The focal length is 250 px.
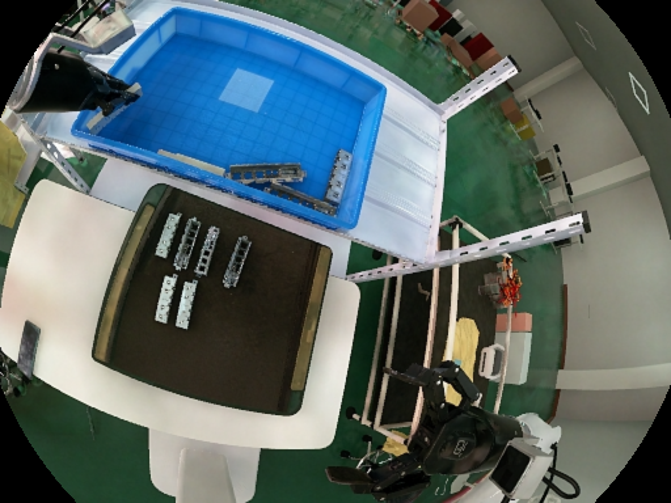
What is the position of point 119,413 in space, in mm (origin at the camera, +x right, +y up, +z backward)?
(-597, -448, -395)

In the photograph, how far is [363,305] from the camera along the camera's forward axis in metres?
1.57

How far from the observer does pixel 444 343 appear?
1.00 meters

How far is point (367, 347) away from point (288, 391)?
1.00 metres

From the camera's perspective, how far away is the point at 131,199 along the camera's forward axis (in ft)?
1.95

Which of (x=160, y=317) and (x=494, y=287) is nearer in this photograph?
(x=160, y=317)

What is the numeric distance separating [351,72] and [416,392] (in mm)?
1532

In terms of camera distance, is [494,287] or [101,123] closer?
[101,123]

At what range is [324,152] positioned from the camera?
1.527 ft

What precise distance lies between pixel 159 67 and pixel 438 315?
4.129ft

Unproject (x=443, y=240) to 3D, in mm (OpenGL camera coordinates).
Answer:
(520, 54, -1118)

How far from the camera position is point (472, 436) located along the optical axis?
0.559 ft

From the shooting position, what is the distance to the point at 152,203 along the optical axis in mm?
532

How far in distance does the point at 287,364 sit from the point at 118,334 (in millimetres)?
464

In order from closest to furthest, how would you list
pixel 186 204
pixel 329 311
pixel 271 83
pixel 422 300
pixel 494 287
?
pixel 271 83
pixel 186 204
pixel 329 311
pixel 494 287
pixel 422 300

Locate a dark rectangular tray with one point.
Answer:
[240, 334]

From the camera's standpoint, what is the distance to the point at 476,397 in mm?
186

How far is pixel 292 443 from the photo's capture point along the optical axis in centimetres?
60.5
